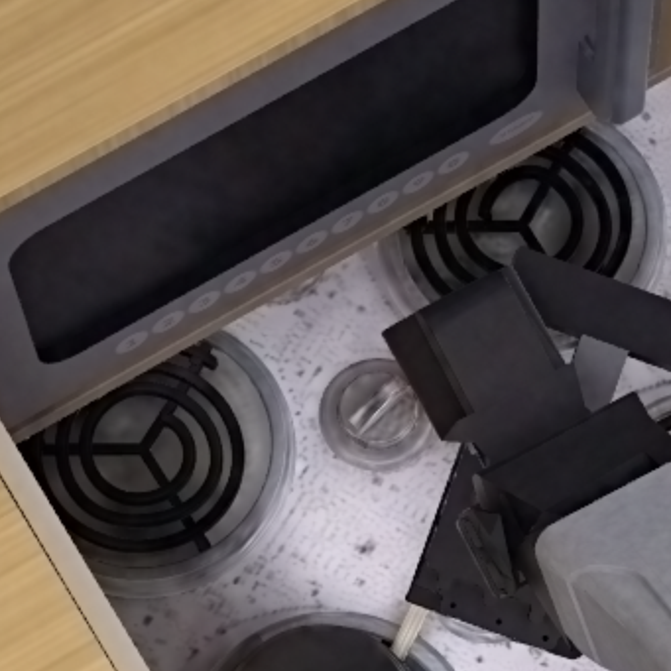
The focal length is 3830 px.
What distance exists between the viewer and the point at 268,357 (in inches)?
69.27

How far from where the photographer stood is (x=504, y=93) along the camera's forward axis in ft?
4.902

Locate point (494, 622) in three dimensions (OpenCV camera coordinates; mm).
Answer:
(65, 117, 1557)

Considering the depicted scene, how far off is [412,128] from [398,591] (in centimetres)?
31.2

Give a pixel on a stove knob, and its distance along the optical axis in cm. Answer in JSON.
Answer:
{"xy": [384, 418], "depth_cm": 173.5}

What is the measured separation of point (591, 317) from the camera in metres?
1.529

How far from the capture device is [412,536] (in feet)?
5.664

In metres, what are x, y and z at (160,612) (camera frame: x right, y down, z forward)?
(-0.078, 0.124, 1.718)

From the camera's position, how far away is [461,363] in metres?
1.434

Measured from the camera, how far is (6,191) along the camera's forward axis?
1304mm

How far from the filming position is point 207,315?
4.935 ft

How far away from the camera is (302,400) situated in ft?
5.746
